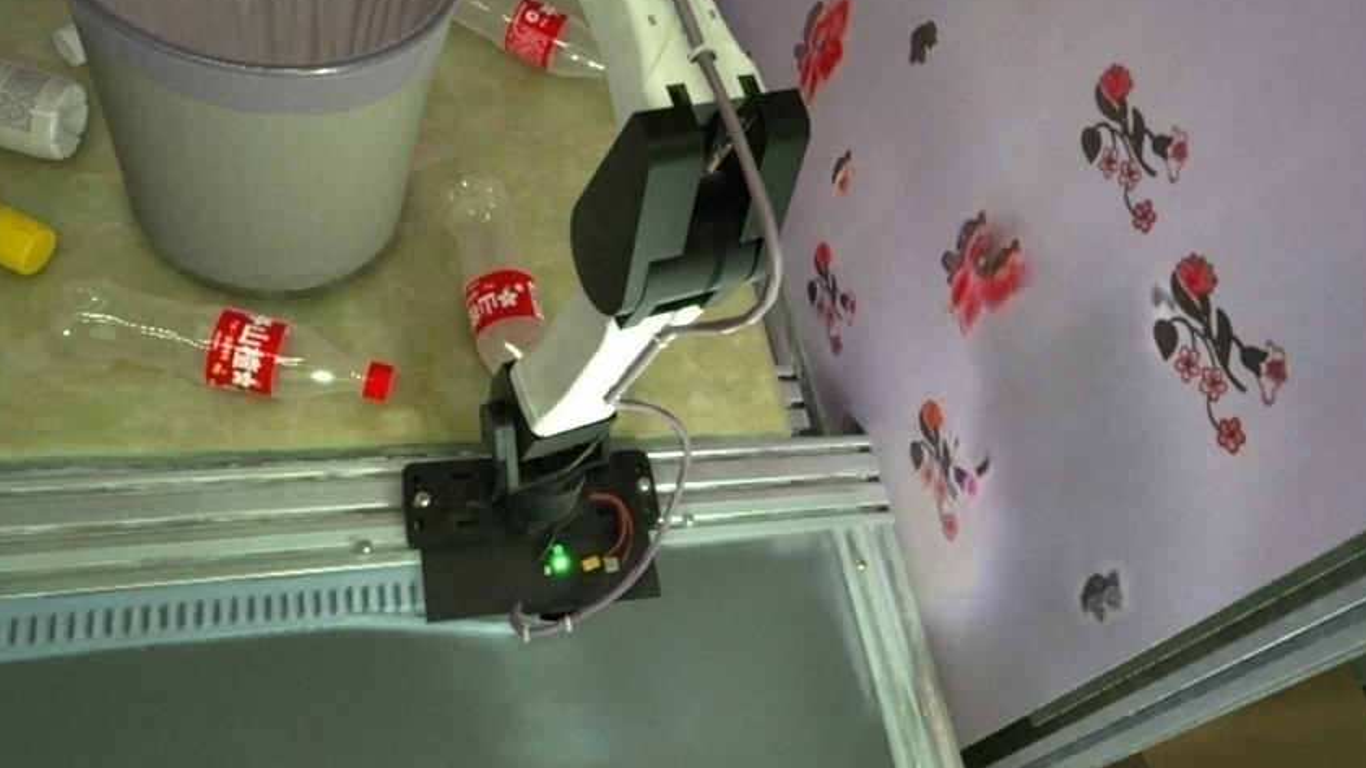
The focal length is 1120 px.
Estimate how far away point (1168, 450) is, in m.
0.696
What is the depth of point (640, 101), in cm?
51.7
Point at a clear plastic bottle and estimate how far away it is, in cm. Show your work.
Location: (510, 296)
Opposite edges: (464, 279), (525, 263)
Apparent span = √((525 − 464)² + (279 − 263)²) = 63 px
Physical span ≈ 5.2 cm
Distance from the camera = focal length × physical span ÷ apparent span = 1120 × 5.2 ÷ 63 = 92.4 cm
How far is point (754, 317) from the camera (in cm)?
56.2
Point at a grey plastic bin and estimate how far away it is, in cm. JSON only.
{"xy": [177, 158], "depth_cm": 76.7}
